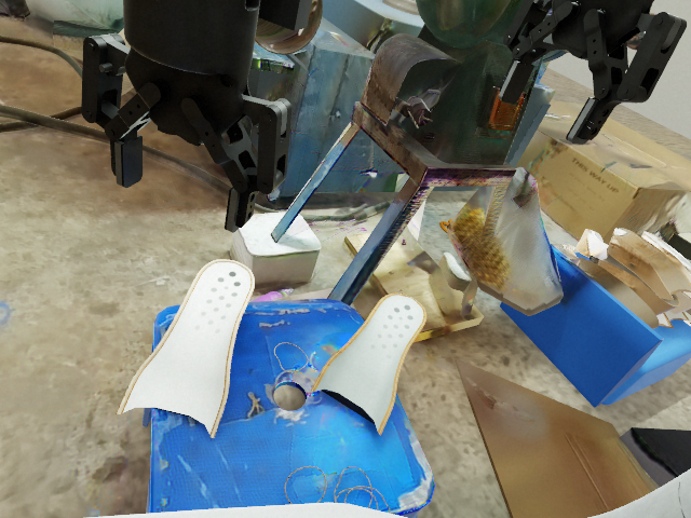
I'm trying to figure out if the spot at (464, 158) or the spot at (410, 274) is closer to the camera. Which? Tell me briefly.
Going with the spot at (464, 158).
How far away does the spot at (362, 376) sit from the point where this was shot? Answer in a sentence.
I'd say 454 millimeters.
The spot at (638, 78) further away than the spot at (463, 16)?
no
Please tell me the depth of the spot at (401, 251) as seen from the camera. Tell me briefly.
1022 millimeters or so.
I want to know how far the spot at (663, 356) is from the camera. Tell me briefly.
About 816 millimeters from the camera.
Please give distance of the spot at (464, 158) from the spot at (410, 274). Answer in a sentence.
It's about 378 millimeters.
